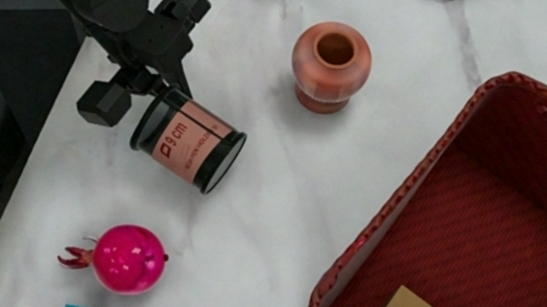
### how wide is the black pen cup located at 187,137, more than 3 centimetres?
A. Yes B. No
A

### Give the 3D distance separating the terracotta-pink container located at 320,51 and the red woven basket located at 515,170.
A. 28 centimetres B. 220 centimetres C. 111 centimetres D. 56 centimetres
A

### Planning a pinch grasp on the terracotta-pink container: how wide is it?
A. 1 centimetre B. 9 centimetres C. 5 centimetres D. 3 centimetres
B

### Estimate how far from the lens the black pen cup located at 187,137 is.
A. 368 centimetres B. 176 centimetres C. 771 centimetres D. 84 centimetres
D

